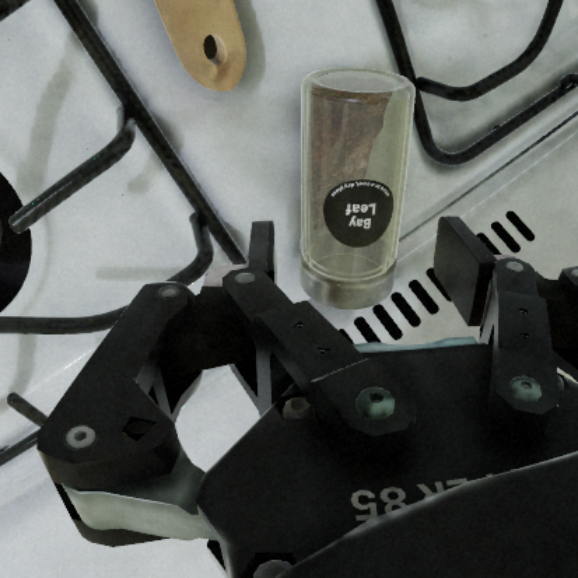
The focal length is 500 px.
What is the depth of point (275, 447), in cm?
7.6
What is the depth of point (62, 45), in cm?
16.1
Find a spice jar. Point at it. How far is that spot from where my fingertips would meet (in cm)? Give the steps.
Where the fingertips would meet: at (354, 240), depth ~ 17.2 cm
Spice jar: at (343, 137), depth ~ 16.9 cm
Forward = object depth - fingertip depth = 16.9 - 17.2 = -0.3 cm
Right of the fingertips ~ -0.4 cm
Down from the fingertips ~ -3.5 cm
Total distance = sqrt(forward**2 + right**2 + down**2) = sqrt((-0.3)**2 + (-0.4)**2 + (-3.5)**2) = 3.5 cm
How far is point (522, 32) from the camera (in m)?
0.25
